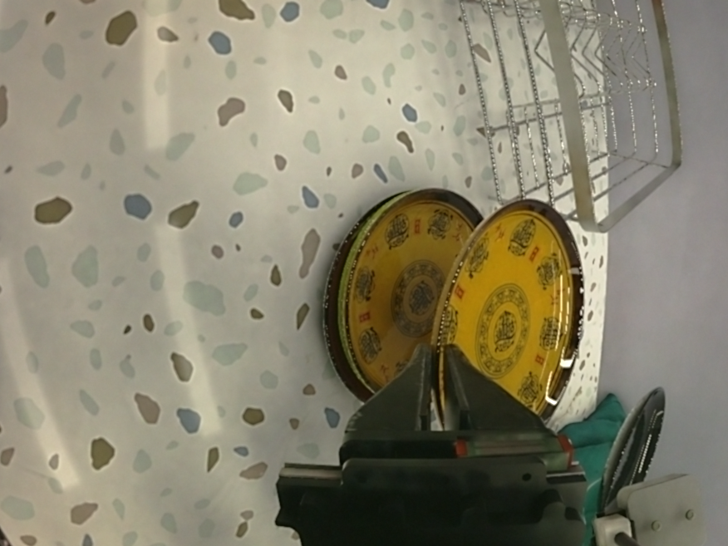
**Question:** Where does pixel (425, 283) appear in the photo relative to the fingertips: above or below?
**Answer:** In the photo, pixel (425, 283) is above the fingertips.

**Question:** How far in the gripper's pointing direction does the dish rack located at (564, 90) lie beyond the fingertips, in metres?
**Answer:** Something like 0.086 metres.

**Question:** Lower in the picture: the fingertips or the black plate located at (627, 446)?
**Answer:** The black plate located at (627, 446) is lower in the picture.

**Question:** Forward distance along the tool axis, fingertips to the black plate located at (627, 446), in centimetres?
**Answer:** Around 14.7 centimetres to go.

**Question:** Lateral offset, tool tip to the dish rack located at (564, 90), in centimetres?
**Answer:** About 8.4 centimetres to the right.

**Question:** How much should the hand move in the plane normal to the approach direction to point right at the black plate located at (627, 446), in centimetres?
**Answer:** Shift 19.0 centimetres to the right and 13.9 centimetres down.

